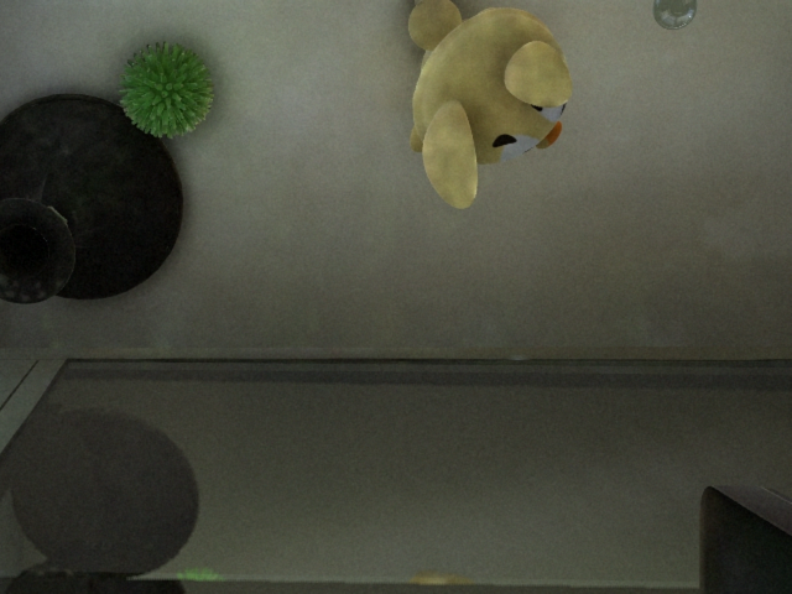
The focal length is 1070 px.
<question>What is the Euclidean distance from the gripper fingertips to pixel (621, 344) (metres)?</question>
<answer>about 0.394 metres</answer>
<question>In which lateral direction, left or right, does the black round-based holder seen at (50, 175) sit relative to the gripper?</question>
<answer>left</answer>
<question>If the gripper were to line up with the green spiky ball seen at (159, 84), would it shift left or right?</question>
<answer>left</answer>
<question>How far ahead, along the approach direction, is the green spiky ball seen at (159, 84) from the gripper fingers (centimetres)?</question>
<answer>about 30.9 centimetres</answer>
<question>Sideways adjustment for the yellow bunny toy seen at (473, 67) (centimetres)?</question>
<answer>right 5.4 centimetres</answer>
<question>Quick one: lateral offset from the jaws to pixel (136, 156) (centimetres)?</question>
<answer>left 7.9 centimetres</answer>
